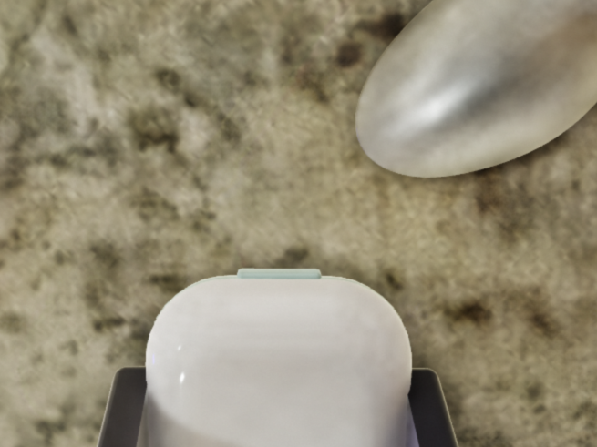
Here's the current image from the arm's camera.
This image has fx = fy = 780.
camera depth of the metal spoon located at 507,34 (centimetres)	13.5
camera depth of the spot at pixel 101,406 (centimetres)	16.2
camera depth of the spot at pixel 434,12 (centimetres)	14.1
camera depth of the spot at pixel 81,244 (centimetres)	15.5
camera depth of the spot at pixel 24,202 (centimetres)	15.2
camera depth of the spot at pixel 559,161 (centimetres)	15.3
